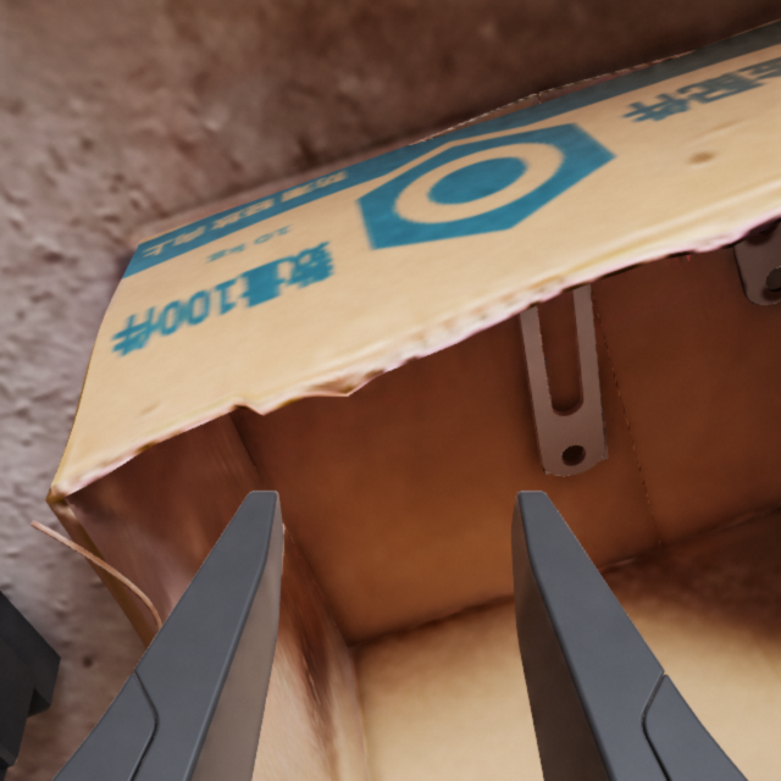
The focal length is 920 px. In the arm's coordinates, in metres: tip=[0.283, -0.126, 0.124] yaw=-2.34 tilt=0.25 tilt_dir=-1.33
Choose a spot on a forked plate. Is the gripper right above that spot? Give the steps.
Forked plate: pixel (587, 414)
Spot straight below the gripper: (312, 142)
Error right in the image ≈ 0.099 m
Error up in the image ≈ -0.104 m
Image right, in the arm's axes = (cos(yaw), sin(yaw)) = (cos(-2.34), sin(-2.34)) = (-0.696, -0.718)
Image up, in the arm's axes = (-sin(yaw), cos(yaw)) = (0.718, -0.696)
Move = error right × image right + error up × image up = 0.099 × (-0.696, -0.718) + (-0.104) × (0.718, -0.696) = (-0.144, 0.001) m
Goal = tip + move = (0.283, -0.126) + (-0.144, 0.001) = (0.139, -0.125) m
Length of the move = √((-0.144)² + 0.001²) = 0.144 m
Lined up (within 0.02 m)? 0.144 ≥ 0.02, so no
